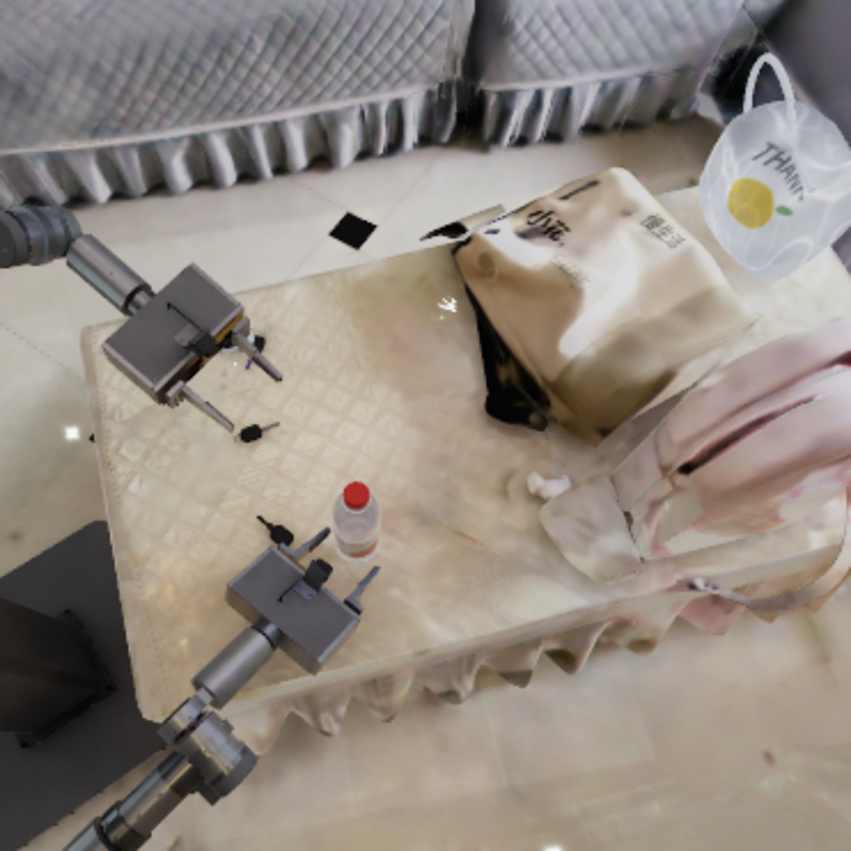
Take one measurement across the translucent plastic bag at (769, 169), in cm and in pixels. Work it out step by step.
Physical size ≈ 25.3 cm
Edges: (720, 136), (850, 225)
Size in the image = √((850 − 720)² + (225 − 136)²) = 158 px
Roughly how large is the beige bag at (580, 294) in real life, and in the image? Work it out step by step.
Physical size ≈ 34.0 cm
Edges: (498, 351), (681, 225)
Size in the image = √((681 − 498)² + (351 − 225)²) = 222 px
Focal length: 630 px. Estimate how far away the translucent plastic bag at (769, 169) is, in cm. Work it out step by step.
Distance from the camera = focal length × physical size ÷ size in the image = 630 × 25.3 ÷ 158 = 100.9 cm
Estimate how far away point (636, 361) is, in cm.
86.4
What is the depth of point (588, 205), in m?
1.016
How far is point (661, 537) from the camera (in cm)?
84.2
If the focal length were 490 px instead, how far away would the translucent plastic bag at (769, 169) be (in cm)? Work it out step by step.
Distance from the camera = focal length × physical size ÷ size in the image = 490 × 25.3 ÷ 158 = 78.5 cm
